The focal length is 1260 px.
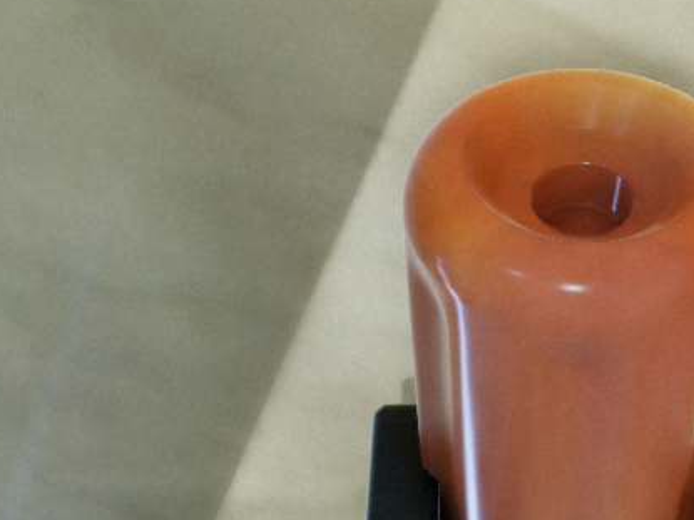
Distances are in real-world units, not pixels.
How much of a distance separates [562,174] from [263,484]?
8.4cm

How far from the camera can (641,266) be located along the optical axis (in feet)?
0.30

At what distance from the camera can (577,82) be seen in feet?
0.35

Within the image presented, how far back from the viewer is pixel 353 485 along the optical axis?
17.4 cm

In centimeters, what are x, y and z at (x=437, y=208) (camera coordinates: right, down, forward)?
(0.7, -0.4, 9.9)

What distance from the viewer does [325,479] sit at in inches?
6.84

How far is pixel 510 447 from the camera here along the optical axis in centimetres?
10.7

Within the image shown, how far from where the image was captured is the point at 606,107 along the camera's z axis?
10.8 centimetres

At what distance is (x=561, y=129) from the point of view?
0.11 m

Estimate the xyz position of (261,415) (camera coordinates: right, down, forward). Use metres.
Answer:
(-0.011, 0.020, 0.165)

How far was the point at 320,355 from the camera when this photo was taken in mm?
155

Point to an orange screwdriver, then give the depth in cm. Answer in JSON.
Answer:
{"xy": [556, 433], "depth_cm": 10.5}
